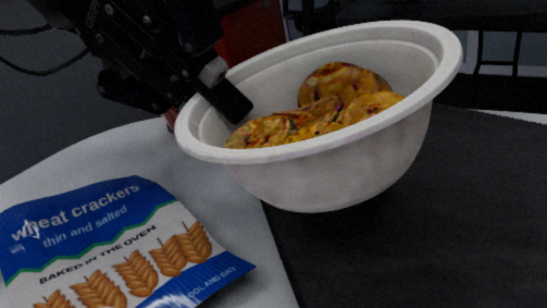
> Depth comparison between the spot at pixel x=90, y=181 and the spot at pixel x=409, y=271: which is farther?
spot at pixel x=90, y=181
> How far away from the viewer does the blue snack bag at x=150, y=276 sit, in inches? Digits only.
9.9
> Answer this for the image: the spot at pixel x=79, y=4 closer to the camera than the spot at pixel x=454, y=140? Answer yes or no.
Yes.
> Could you estimate how far the spot at pixel x=258, y=62 is from the camera, in inches? Digits only.
10.7
> What's the camera's distance to the spot at pixel x=28, y=306, in inches? Digits only.
9.8
